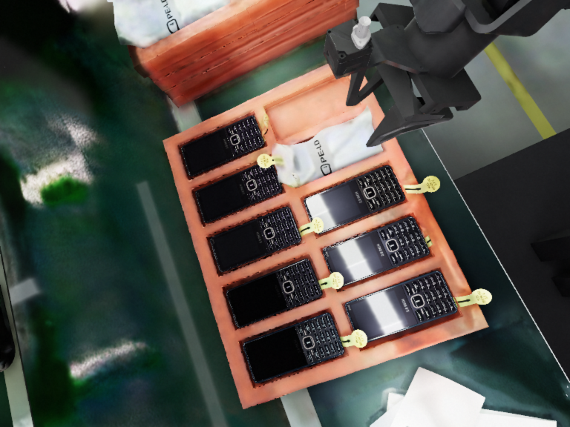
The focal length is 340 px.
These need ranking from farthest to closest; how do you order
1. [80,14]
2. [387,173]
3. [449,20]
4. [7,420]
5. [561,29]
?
[561,29], [80,14], [7,420], [387,173], [449,20]

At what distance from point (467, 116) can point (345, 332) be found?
1.077m

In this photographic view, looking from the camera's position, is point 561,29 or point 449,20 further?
point 561,29

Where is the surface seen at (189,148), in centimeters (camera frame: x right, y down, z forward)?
(-14.8, -10.1, 53.6)

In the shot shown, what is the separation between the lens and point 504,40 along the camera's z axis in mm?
1231

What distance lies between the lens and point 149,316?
0.531 meters

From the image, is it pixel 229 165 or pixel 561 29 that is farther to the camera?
pixel 561 29

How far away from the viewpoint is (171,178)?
56.6 cm

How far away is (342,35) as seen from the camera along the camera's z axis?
0.231 meters

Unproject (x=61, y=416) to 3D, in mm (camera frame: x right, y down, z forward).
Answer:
(-345, 314, 533)

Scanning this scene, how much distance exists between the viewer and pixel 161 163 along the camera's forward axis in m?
0.575

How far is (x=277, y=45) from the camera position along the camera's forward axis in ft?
1.736

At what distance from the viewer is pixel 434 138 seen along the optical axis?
122.2 centimetres

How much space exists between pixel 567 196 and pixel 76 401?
1.159 meters

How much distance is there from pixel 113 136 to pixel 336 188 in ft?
1.341

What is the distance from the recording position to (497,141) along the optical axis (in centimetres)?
117.5

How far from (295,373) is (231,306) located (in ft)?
0.395
